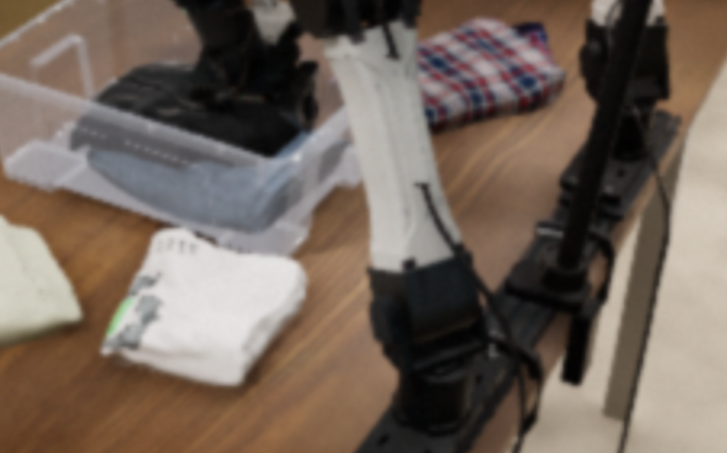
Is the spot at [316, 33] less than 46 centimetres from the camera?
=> Nope.
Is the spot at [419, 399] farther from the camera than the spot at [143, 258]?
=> Nope.
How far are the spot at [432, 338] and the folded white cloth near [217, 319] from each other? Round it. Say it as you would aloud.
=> Twenty-four centimetres.
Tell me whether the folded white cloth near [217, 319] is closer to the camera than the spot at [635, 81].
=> Yep.
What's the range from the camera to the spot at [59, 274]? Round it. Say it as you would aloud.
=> One hundred forty-one centimetres.
